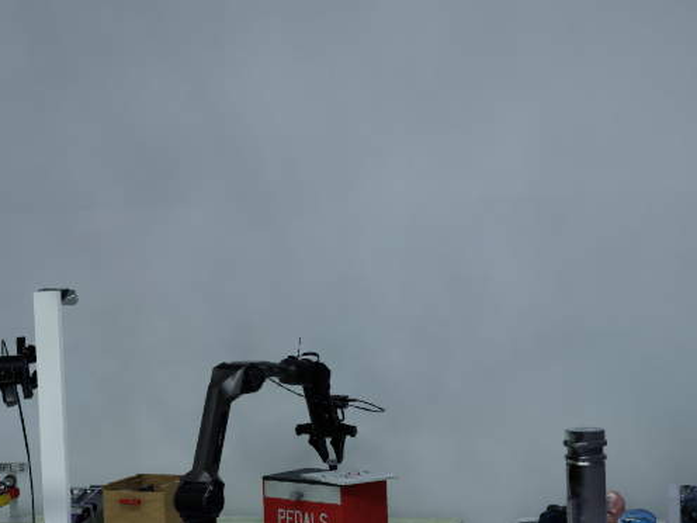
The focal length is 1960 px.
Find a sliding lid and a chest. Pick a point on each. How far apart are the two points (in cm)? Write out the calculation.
Sliding lid: at (350, 478), depth ≈ 431.8 cm
Chest: at (308, 511), depth ≈ 436.8 cm
Gap across the image ≈ 11.9 cm
Depth gap = 436.8 - 431.8 = 5.0 cm
Straight-line distance = √(gap across the image² + depth gap²) = √(11.9² + 5.0²) = 12.9 cm
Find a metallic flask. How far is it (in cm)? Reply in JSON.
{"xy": [579, 502], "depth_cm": 401.9}
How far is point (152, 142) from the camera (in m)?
4.72
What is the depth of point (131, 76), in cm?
472.5
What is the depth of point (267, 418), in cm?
469.0
